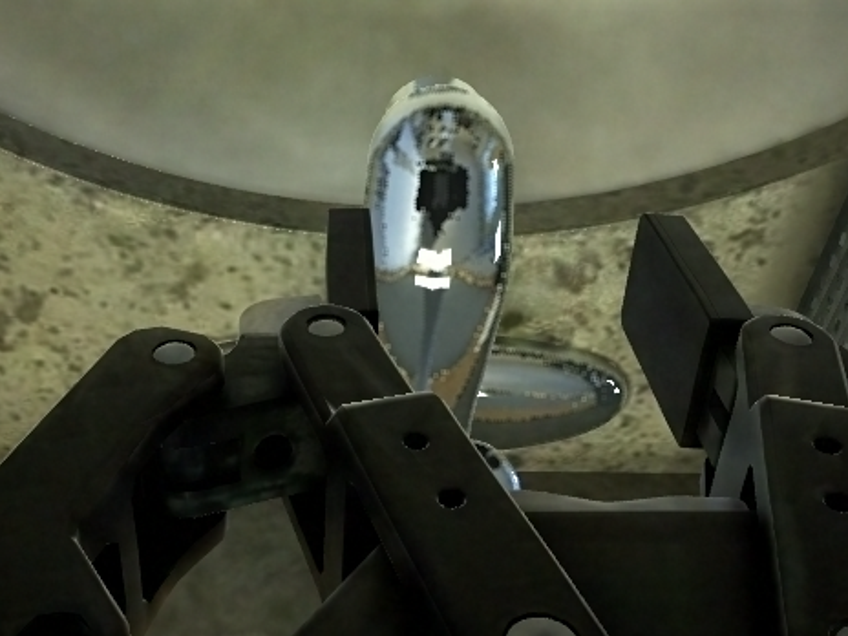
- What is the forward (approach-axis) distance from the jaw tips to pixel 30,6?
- Around 17.6 centimeters.
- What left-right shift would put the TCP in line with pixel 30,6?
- 12.0 centimeters left.
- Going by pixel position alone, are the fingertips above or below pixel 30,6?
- Below.
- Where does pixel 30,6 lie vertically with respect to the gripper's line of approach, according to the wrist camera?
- 0.1 centimeters up.
